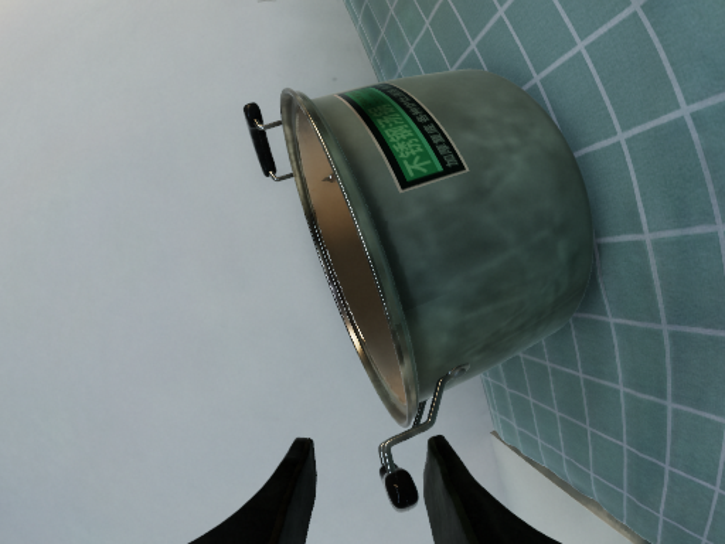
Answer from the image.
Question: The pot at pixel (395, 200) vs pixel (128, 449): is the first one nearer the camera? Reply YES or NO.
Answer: YES

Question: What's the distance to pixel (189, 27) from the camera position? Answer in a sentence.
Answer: The z-distance from the camera to pixel (189, 27) is 34.2 cm.

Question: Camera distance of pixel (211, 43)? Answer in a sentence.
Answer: Pixel (211, 43) lies at roughly 34.9 cm from the camera.

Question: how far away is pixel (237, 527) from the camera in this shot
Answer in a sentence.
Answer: The camera is separated from pixel (237, 527) by 6.9 cm.

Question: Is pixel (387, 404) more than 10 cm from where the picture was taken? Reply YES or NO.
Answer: YES

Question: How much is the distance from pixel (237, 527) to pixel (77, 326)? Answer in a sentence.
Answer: The distance from pixel (237, 527) to pixel (77, 326) is 39.6 cm.

